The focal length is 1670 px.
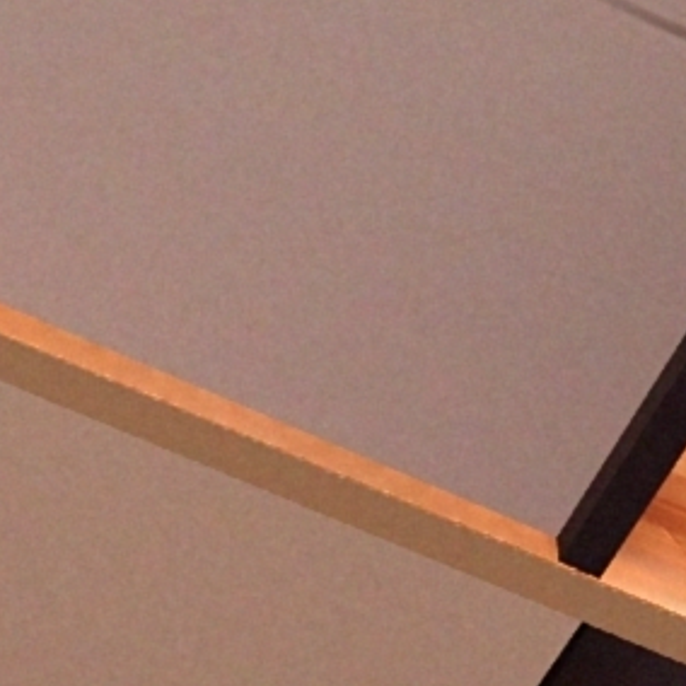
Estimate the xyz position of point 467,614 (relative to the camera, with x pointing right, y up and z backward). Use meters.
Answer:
(0.030, -0.065, -0.405)

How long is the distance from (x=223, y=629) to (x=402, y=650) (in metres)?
0.044

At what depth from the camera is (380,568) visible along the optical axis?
40.0 centimetres

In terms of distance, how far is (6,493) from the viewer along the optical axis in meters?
0.395

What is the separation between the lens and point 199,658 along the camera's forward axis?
0.417 metres

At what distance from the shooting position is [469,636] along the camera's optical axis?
0.408m

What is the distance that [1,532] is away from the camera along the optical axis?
40.1 centimetres

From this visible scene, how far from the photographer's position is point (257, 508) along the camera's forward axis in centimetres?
39.3

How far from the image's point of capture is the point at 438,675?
0.415 metres

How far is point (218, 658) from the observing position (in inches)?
16.39

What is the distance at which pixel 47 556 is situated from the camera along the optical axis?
1.325ft

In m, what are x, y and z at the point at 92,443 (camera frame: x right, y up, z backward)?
(-0.058, -0.023, -0.387)

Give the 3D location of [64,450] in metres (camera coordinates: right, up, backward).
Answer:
(-0.066, -0.025, -0.388)
